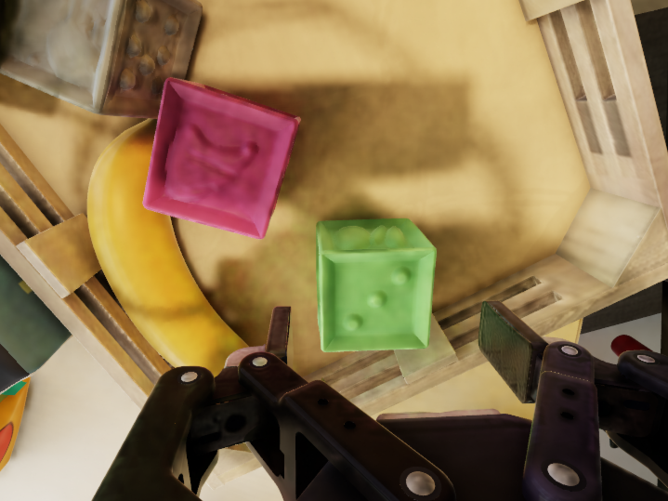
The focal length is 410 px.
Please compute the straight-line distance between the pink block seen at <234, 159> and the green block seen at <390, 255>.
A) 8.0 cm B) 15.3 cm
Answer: A) 8.0 cm
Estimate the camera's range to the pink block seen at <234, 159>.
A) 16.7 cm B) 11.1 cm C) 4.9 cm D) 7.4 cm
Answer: A) 16.7 cm
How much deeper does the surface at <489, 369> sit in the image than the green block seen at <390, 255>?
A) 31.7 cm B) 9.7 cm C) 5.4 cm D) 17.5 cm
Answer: B) 9.7 cm
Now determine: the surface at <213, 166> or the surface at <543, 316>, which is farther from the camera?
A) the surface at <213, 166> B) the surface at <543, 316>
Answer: B) the surface at <543, 316>
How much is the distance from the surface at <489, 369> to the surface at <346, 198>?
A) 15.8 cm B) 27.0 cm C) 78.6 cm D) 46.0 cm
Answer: A) 15.8 cm
